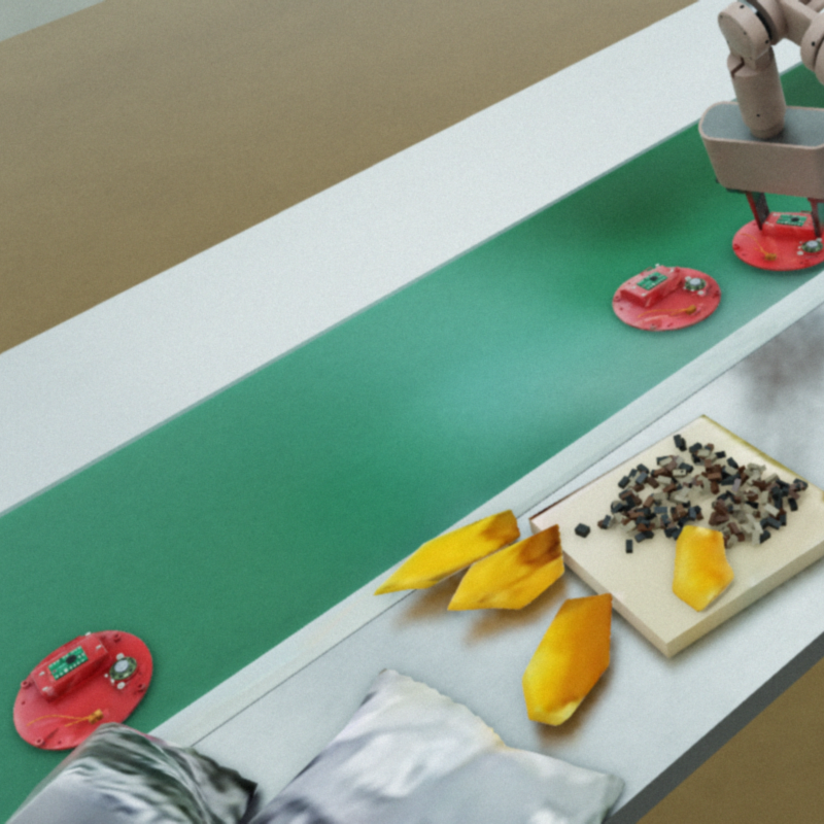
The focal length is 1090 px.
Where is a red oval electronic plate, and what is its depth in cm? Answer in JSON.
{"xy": [72, 686], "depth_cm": 99.1}
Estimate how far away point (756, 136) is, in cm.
117.1
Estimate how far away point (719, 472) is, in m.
1.023
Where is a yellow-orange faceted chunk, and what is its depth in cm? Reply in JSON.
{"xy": [556, 670], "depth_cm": 88.3}
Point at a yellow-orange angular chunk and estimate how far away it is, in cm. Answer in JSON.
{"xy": [499, 575], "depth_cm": 97.1}
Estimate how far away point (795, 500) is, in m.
0.987
